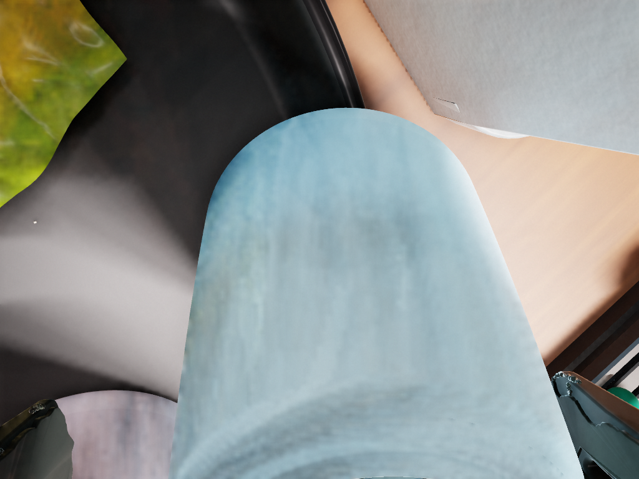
Q1. What's the distance to pixel column 441, row 144 from the camera position?
A1. It's 12.6 centimetres away.

Q2. I want to know how far pixel column 628, row 473 is from the camera.
A2. About 7.1 centimetres.

Q3. Can you tell if pixel column 405, row 143 is more than 20 centimetres away from the camera?
A3. no

Q4. Find the real distance, not the image one, between pixel column 441, row 144 and pixel column 98, row 321.
A4. Looks like 10.2 centimetres.

Q5. Who's closer to the camera, pixel column 114, row 38 or pixel column 198, row 433?
A5. Pixel column 198, row 433 is the nearer one.

Q6. Work out how far pixel column 311, row 275 is from the camera's viewpoint.
A6. That's 7.3 centimetres.

Q7. Check whether the distance from the camera to pixel column 98, row 321 is below 20 centimetres.
A7. yes

Q8. Estimate the distance that separates pixel column 114, row 38 and pixel column 628, row 473.
A8. About 12.4 centimetres apart.

